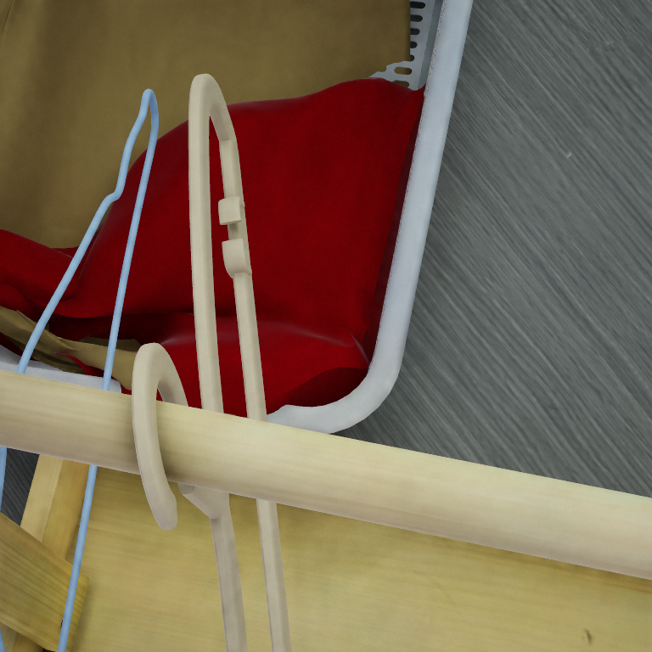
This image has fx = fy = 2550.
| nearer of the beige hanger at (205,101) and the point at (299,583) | The beige hanger at (205,101). |
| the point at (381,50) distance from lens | 157 centimeters. |
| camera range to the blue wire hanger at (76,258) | 109 centimeters. |
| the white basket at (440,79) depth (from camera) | 144 centimeters. |
